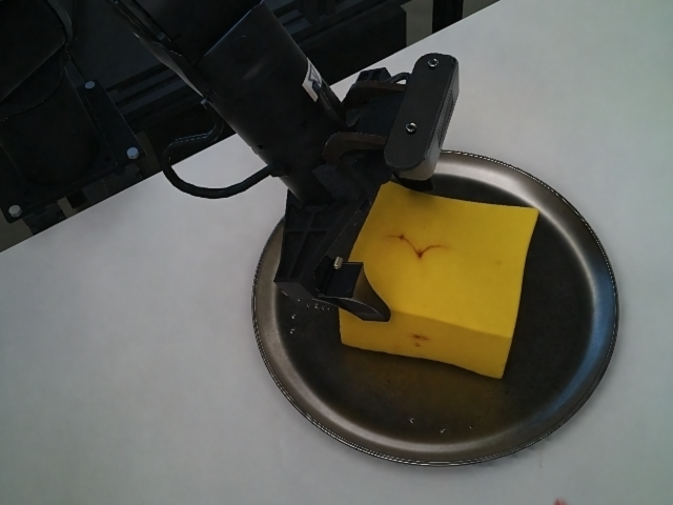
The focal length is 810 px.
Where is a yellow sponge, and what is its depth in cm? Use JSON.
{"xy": [472, 302], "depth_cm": 53.1}
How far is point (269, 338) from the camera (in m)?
0.59
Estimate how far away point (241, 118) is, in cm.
43.2
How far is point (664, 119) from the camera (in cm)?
68.6
